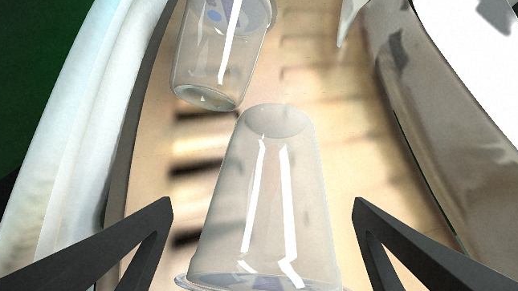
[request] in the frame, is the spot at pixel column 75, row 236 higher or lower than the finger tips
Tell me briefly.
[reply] In the frame, the spot at pixel column 75, row 236 appears lower than the finger tips.
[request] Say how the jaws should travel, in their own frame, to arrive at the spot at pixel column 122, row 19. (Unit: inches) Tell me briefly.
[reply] It needs 3.9 inches to the left, 3.6 inches up and 3.1 inches forward.
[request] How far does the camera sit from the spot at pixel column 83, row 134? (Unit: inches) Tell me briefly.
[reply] Roughly 4.3 inches.
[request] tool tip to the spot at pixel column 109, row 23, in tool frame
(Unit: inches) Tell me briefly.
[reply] Approximately 3.9 inches to the left, 3.4 inches up and 2.6 inches forward.
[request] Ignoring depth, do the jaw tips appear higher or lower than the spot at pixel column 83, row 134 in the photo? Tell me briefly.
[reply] In the photo, the jaw tips appear lower than the spot at pixel column 83, row 134.
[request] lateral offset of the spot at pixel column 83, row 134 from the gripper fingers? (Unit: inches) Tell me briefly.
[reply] About 3.7 inches to the left.
